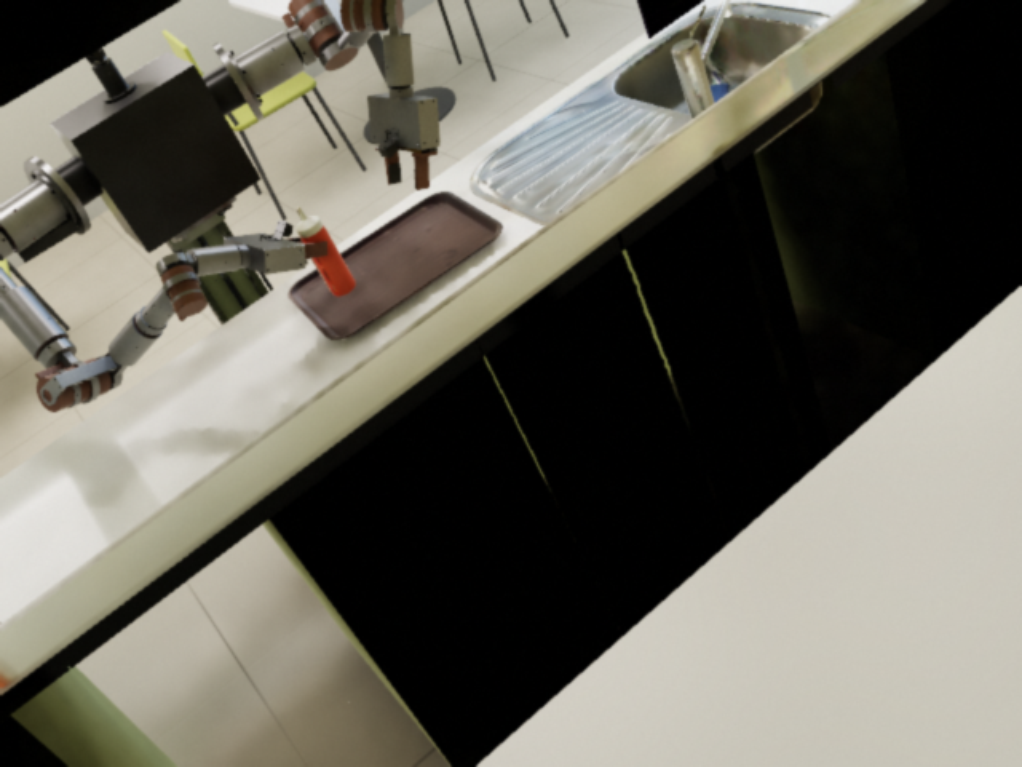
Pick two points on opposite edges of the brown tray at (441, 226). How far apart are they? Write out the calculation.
Real size ≈ 41.5 cm
Edges: (309, 319), (477, 207)
Apparent size = √((477 − 309)² + (319 − 207)²) = 202 px
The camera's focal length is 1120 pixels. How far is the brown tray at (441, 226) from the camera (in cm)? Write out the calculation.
Distance = focal length × real size ÷ apparent size = 1120 × 41.5 ÷ 202 = 230.1 cm
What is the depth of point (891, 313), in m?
2.849
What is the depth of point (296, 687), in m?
2.773
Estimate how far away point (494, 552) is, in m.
2.211
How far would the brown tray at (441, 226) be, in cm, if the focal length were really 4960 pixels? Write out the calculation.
Distance = focal length × real size ÷ apparent size = 4960 × 41.5 ÷ 202 = 1019.0 cm
